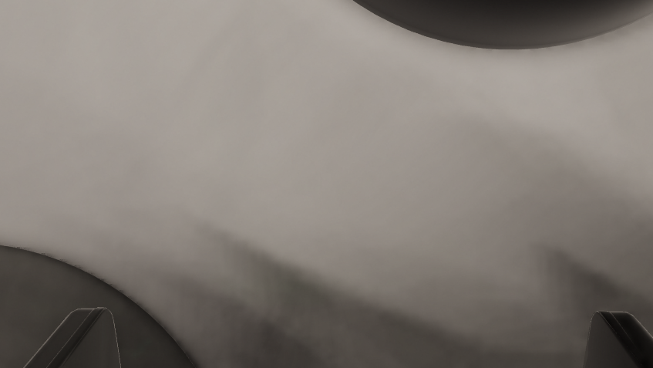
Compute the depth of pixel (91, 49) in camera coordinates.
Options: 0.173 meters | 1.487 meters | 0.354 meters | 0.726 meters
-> 0.173 meters
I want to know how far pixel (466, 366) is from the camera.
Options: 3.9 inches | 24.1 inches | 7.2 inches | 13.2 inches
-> 7.2 inches
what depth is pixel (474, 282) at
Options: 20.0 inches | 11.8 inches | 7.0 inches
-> 7.0 inches
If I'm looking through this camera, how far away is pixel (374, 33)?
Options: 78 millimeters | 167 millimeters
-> 167 millimeters
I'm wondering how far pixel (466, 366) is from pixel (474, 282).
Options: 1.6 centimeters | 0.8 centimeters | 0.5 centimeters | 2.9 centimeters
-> 2.9 centimeters
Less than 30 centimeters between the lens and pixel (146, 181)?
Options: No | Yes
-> Yes
